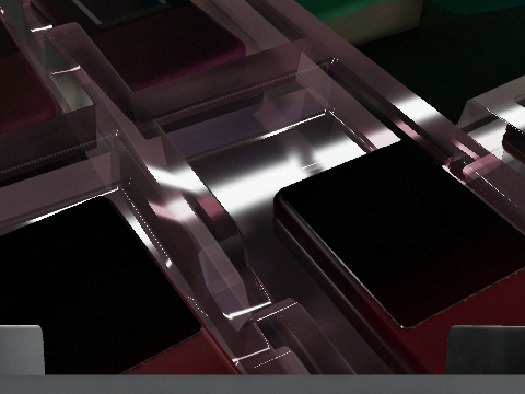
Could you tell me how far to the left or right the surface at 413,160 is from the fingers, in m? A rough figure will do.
0.05 m to the right
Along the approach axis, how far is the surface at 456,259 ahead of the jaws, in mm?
roughly 81 mm
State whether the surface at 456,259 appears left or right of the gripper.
right
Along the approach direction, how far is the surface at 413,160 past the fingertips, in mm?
roughly 116 mm
